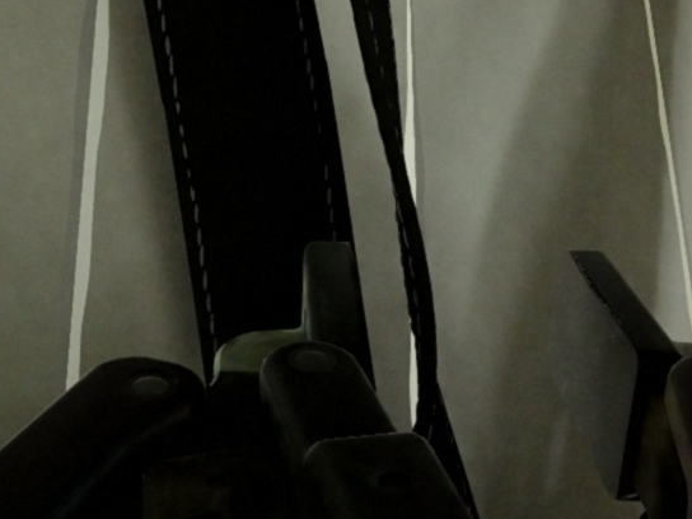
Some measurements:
How much distance separates the camera from point column 247, row 319 (m)? Just the number.
Answer: 0.187
For this image, determine the depth of point column 107, row 269. Use m. Just the number.
Answer: 0.200
Point column 618, row 313: less than 0.33m from camera? Answer yes or no.
Answer: yes
Now find how far point column 78, row 461 is from point column 107, row 269. Use m. Just the number.
Answer: 0.100
Work out how far point column 496, row 75 is from the camera's viewpoint. Use m. Just the number.
Answer: 0.266
